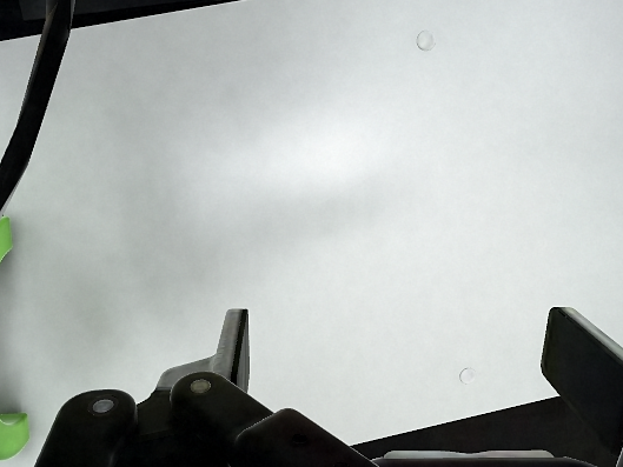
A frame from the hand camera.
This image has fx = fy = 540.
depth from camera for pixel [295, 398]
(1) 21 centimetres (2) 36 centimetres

2

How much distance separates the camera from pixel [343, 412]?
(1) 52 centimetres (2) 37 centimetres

2

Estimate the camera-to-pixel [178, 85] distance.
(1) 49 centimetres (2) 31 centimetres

2

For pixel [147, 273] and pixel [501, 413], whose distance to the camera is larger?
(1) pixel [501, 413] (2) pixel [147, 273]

1

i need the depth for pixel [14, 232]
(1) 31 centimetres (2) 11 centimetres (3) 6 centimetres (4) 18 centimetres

1

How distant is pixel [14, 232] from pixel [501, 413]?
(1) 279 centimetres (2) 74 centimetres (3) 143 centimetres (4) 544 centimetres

3

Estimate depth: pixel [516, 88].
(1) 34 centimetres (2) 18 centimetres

1

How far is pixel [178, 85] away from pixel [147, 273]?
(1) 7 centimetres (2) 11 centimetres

2

